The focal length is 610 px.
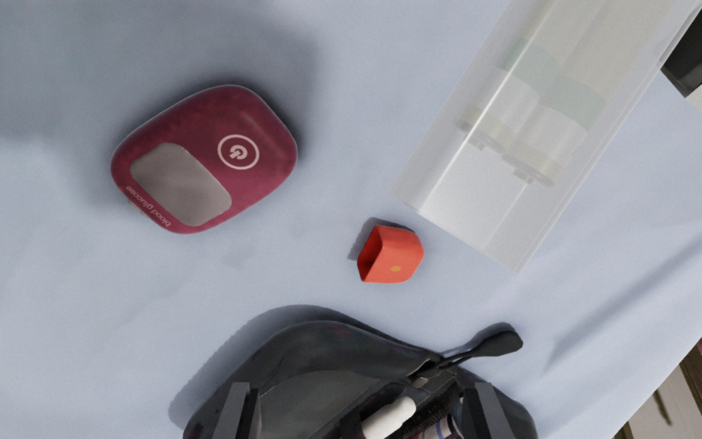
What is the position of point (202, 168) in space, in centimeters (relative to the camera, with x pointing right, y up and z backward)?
(-6.2, 2.1, -25.3)

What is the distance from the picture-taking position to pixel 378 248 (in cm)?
29.7

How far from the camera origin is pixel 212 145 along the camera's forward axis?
24.6 cm

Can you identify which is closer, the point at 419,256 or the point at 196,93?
the point at 196,93

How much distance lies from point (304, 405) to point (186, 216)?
16.2 centimetres

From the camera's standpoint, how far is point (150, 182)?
259 millimetres

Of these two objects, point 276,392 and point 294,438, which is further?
point 294,438

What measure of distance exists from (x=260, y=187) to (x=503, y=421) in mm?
150

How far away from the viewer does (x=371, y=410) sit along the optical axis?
0.385 m

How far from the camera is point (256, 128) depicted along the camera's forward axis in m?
0.240

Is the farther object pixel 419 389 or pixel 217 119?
pixel 419 389

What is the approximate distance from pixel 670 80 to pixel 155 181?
0.208 m

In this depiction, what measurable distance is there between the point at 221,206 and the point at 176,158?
0.029 meters

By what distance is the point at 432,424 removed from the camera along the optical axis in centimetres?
37.3

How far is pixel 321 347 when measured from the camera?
30.7cm

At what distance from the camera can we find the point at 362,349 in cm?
31.7

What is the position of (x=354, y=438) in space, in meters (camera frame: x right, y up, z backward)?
(0.002, -0.135, -0.376)
